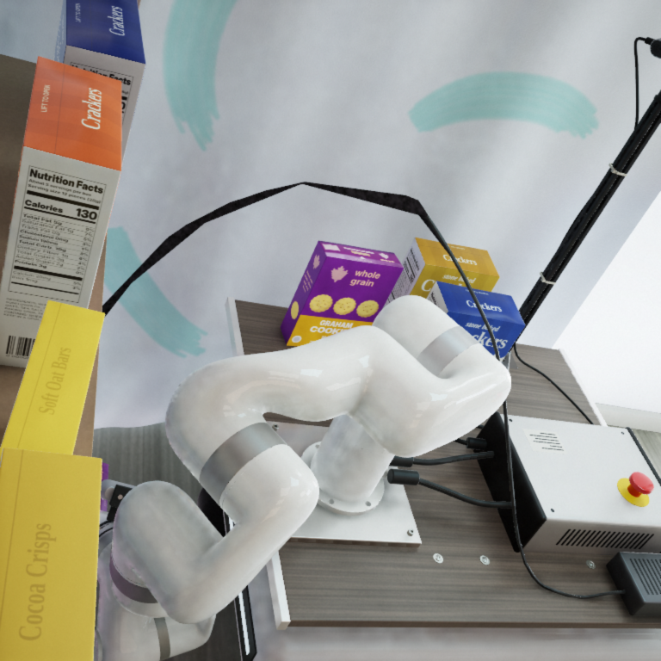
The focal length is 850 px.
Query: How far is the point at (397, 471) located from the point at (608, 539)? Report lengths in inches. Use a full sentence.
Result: The segment joining the point at (397, 471) and the point at (608, 539) has a length of 13.5 inches.
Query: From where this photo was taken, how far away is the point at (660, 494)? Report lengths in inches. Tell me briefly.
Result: The scene depth at the point at (660, 494) is 51.4 inches.
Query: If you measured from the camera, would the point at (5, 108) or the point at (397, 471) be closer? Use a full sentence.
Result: Between the point at (397, 471) and the point at (5, 108), the nearer to the camera turns out to be the point at (5, 108).
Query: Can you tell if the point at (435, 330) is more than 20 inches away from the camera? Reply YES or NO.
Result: YES
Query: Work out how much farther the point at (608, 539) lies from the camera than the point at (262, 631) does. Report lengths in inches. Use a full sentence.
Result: The depth offset of the point at (608, 539) relative to the point at (262, 631) is 7.2 inches.
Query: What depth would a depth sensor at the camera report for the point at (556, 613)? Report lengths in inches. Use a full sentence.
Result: Along the camera's viewing axis, the point at (556, 613) is 45.7 inches out.
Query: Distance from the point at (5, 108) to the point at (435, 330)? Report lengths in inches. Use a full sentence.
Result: The vector from the point at (435, 330) to the point at (5, 108) has a length of 22.3 inches.
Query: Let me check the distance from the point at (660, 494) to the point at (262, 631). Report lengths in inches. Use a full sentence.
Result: The straight-line distance between the point at (660, 494) and the point at (262, 631) is 25.8 inches.
